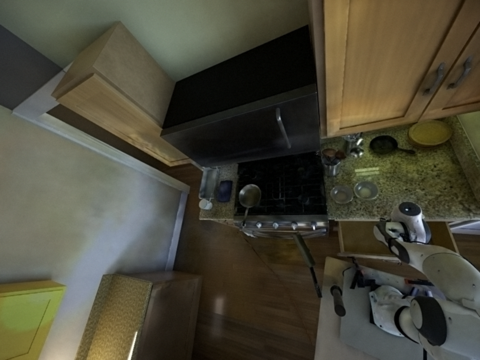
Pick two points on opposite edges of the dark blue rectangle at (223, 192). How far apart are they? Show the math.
Real span: about 21.8 cm
Edge pixels: (223, 202), (225, 180)
Span in the image = sqrt((225 - 223)^2 + (202 - 180)^2) = 22 px
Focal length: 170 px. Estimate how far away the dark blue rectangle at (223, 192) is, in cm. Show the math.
Depth = focal length * real span / span in the image = 170 * 21.8 / 22 = 168.5 cm
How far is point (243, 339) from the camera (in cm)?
194.9
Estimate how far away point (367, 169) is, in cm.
123.5
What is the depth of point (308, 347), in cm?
168.8
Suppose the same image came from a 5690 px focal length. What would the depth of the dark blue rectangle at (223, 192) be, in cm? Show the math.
Depth = focal length * real span / span in the image = 5690 * 21.8 / 22 = 5638.3 cm
